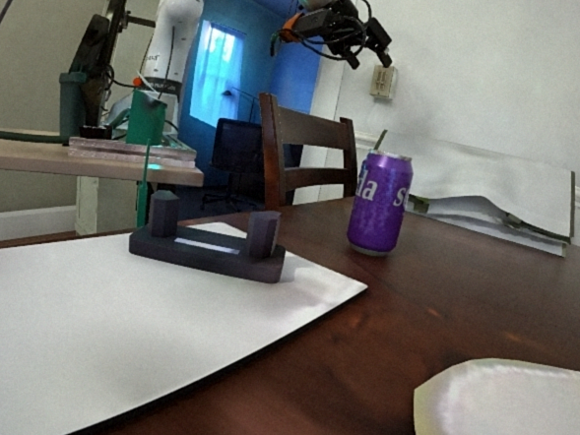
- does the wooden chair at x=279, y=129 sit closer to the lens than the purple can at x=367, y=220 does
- Nope.
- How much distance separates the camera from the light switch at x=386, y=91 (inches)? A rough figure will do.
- 42 inches.
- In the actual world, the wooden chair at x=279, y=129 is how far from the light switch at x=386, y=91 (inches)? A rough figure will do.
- 24 inches.
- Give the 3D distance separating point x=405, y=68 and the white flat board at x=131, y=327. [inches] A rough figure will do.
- 46 inches.
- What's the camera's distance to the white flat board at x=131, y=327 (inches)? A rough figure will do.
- 7 inches.
